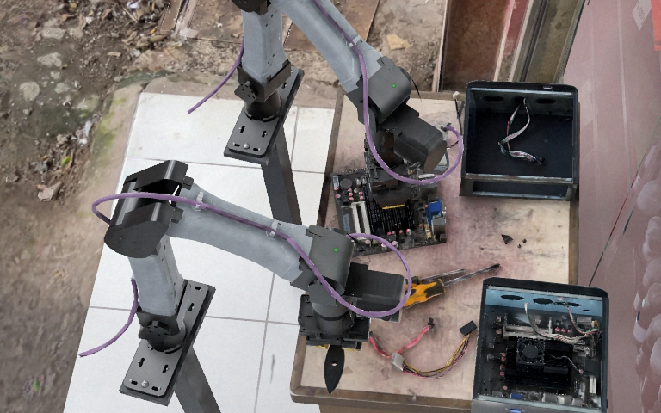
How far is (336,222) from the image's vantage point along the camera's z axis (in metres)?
1.857

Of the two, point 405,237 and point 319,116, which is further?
point 319,116

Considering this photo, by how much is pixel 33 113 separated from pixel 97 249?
1.682ft

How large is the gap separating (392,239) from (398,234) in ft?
0.068

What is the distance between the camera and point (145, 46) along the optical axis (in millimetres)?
2971

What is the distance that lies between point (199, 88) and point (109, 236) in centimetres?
146.1

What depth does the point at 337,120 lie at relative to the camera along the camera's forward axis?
1.968 m

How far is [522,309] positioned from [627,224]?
21.5 centimetres

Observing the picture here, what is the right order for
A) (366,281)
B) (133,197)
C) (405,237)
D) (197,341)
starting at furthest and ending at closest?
(197,341), (405,237), (366,281), (133,197)

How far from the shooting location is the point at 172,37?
2.953m

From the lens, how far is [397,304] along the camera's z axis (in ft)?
4.746

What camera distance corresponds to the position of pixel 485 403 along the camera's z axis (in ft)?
5.316

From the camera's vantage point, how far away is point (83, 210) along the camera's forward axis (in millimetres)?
2684

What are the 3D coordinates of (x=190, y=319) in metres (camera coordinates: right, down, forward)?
(-0.222, 0.179, 1.751)

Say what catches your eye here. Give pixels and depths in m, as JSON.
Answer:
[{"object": "empty black pc case", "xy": [517, 151], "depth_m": 1.878}, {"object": "black handled cleaning brush", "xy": [332, 372], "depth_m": 1.599}, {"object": "long yellow handled screwdriver", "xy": [429, 290], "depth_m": 1.747}]

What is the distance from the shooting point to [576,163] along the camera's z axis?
1.808 m

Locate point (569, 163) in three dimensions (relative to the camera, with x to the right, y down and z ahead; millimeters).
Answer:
(406, -72, 1879)

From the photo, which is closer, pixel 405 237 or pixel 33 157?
pixel 405 237
